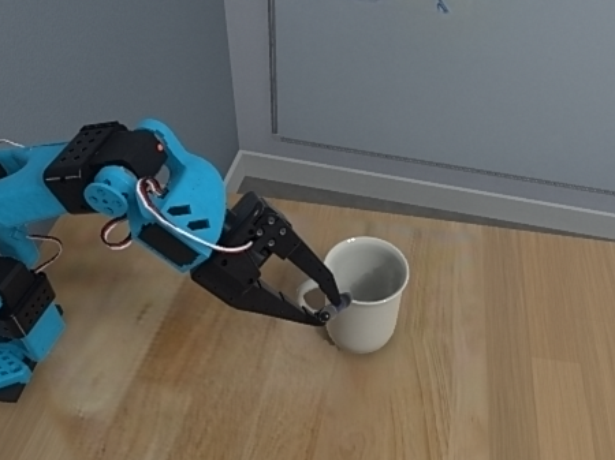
Can you tell if pixel <33, 224> is more than 0.4 metres away from the camera? Answer: yes
What is the distance between the camera and pixel <487, 33> (meters)? Just the number. Answer: 1.365
is pixel <530, 219> further away than 1 metre from cam Answer: yes
In the actual world, pixel <75, 67> is how far from pixel <413, 438> (meters)? Just the number. Answer: 0.742
